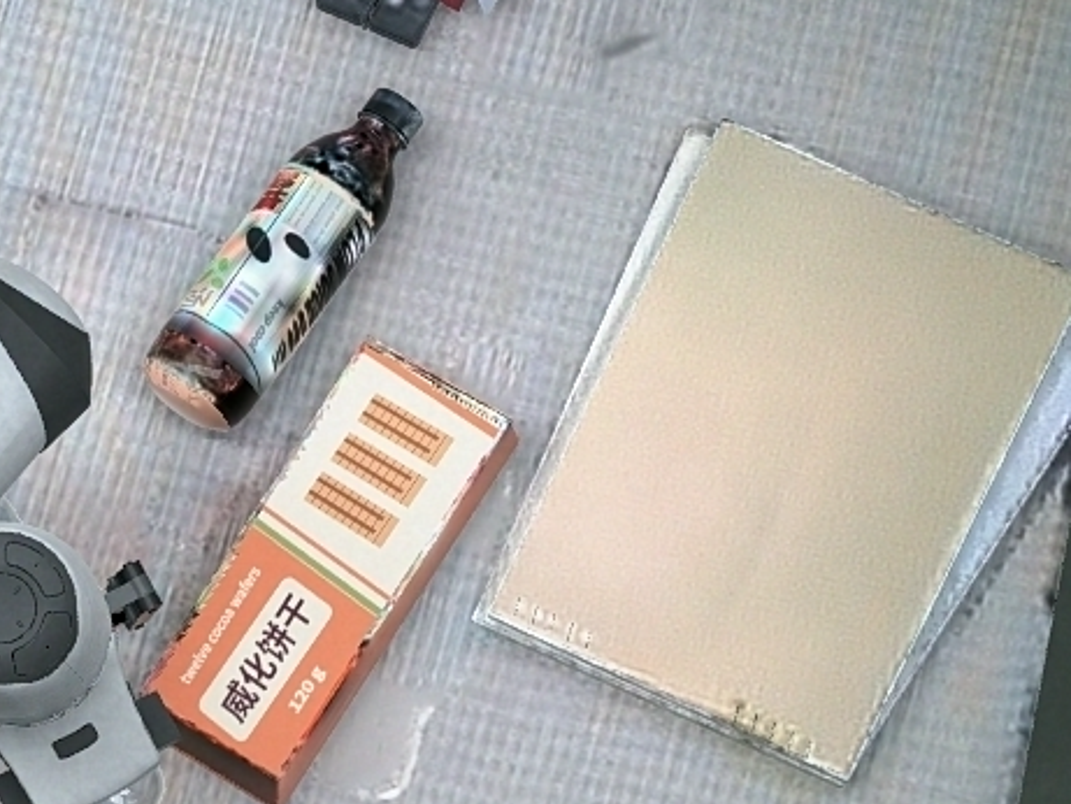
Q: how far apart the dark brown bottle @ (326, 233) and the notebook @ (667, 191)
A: 0.6 ft
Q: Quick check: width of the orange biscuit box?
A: 0.3 ft
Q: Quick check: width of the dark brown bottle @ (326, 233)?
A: 0.2 ft
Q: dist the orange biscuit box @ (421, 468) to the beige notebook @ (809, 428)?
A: 0.7 ft
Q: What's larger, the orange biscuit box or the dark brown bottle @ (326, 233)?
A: the orange biscuit box
